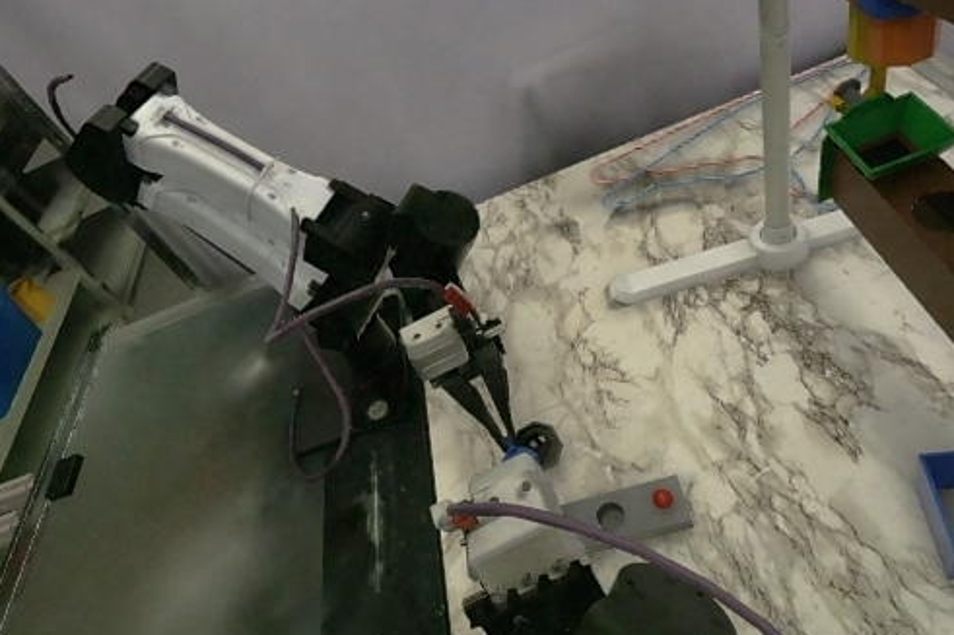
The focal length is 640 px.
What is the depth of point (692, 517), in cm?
55.9
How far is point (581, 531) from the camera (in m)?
0.272
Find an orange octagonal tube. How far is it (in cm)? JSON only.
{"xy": [921, 35], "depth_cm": 35.5}
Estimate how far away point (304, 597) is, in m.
0.641
